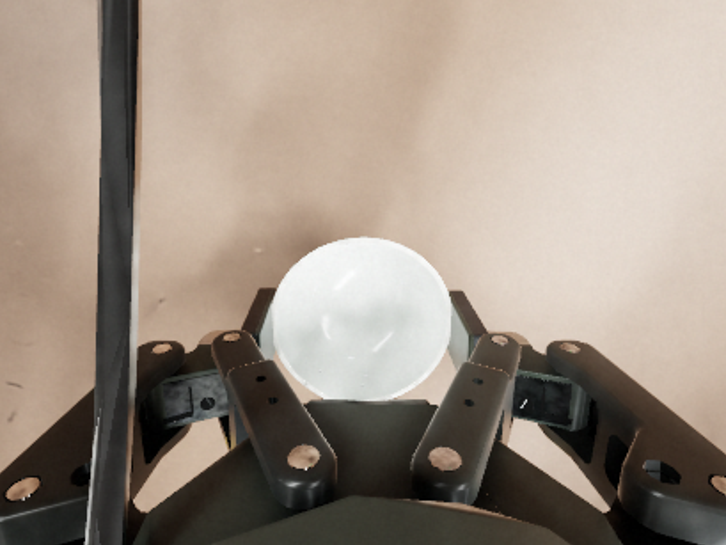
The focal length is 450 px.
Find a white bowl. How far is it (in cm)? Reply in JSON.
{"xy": [370, 339], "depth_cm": 18.7}
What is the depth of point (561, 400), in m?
0.123
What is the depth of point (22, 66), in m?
0.186
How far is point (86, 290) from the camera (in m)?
0.213
